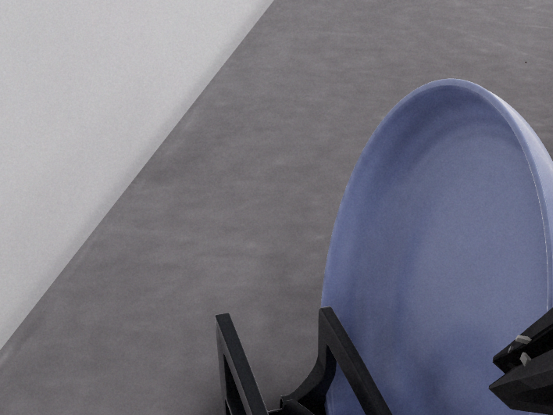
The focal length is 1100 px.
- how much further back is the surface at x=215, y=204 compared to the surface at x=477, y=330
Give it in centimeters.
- 29.6 cm
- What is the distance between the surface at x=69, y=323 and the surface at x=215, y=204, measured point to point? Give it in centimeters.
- 15.7 cm
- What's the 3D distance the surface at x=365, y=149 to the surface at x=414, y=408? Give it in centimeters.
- 12.4 cm
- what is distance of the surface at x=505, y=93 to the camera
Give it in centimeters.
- 90.2 cm
